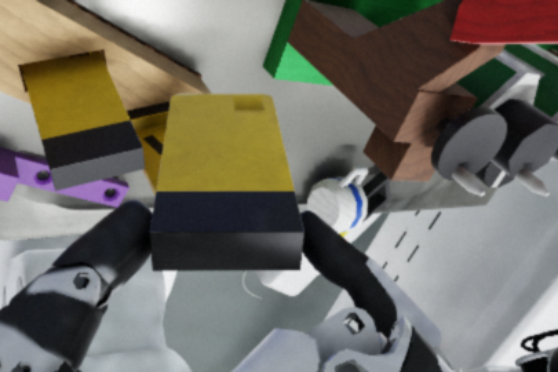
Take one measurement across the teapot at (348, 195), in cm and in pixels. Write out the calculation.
Actual span ~ 3.8 cm
Edges: (341, 177), (360, 225)
Apparent span = sqrt((360 - 341)**2 + (225 - 177)**2) = 52 px
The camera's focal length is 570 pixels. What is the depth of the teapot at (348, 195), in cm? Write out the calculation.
Distance from the camera = focal length * actual span / apparent span = 570 * 3.8 / 52 = 41.7 cm
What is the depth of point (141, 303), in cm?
82.1
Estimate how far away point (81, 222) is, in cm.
35.6
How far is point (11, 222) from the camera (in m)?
0.336
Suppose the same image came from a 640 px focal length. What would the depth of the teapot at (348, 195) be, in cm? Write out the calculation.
Distance from the camera = focal length * actual span / apparent span = 640 * 3.8 / 52 = 46.8 cm
